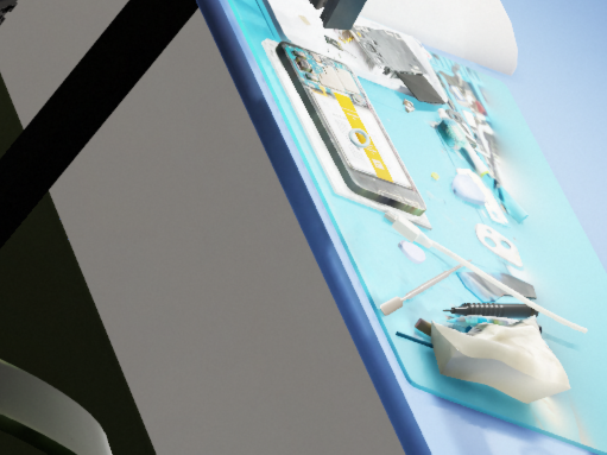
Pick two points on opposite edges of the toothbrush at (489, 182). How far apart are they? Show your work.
Real size ≈ 9.8 cm
Edge pixels: (440, 119), (520, 222)
Size in the image = √((520 − 440)² + (222 − 119)²) = 130 px
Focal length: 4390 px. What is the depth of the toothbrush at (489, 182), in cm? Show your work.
Distance from the camera = focal length × real size ÷ size in the image = 4390 × 9.8 ÷ 130 = 330.9 cm
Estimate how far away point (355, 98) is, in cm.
319.0
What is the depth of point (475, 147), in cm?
328.3
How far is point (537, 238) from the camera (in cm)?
322.6
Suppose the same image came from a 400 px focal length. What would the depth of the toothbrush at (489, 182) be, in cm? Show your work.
Distance from the camera = focal length × real size ÷ size in the image = 400 × 9.8 ÷ 130 = 30.2 cm
